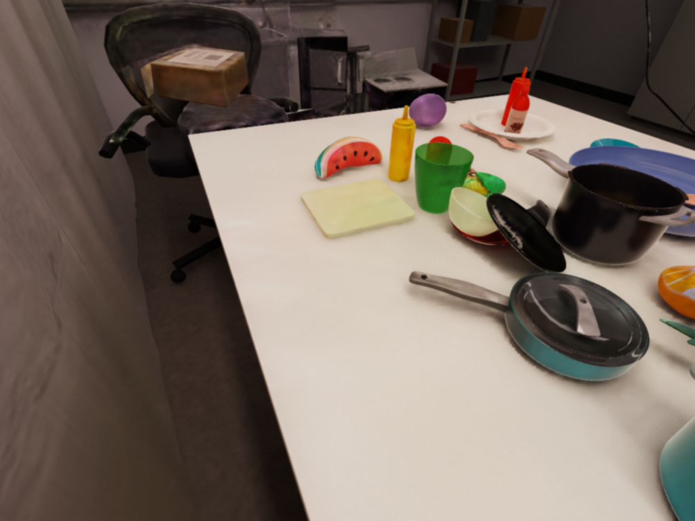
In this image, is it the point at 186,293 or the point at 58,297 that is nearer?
the point at 58,297

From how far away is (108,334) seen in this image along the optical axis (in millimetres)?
695

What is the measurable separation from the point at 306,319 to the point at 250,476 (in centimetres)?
80.5

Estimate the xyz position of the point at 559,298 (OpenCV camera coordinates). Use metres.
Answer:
(0.206, 0.037, 0.342)

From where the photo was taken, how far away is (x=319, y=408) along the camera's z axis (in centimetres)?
28.0

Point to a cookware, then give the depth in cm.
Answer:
[563, 311], 33.0 cm

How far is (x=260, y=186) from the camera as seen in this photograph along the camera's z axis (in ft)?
1.837

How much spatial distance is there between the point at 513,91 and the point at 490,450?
2.425ft

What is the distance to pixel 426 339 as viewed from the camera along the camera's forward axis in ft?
1.098

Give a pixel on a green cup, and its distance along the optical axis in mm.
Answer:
[440,177], 454 mm

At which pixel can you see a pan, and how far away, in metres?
[577,369], 0.288 metres

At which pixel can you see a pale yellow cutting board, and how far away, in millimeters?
(370, 209), 494 millimeters

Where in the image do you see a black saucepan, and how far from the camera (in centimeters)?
[592, 207], 39.2 centimeters

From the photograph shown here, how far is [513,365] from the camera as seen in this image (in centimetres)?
31.4

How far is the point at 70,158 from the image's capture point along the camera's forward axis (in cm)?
95.6

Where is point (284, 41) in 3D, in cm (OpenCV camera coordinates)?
(-29.2, -102.1, 164.0)

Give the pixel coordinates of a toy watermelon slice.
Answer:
(340, 158)

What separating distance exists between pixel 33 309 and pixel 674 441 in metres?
0.602

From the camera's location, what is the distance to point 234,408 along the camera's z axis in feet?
3.523

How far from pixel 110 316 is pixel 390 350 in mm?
688

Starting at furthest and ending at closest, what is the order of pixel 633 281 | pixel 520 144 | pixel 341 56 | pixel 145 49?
pixel 341 56 → pixel 145 49 → pixel 520 144 → pixel 633 281

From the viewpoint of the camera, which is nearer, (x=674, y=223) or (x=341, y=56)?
(x=674, y=223)

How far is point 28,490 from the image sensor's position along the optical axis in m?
0.347
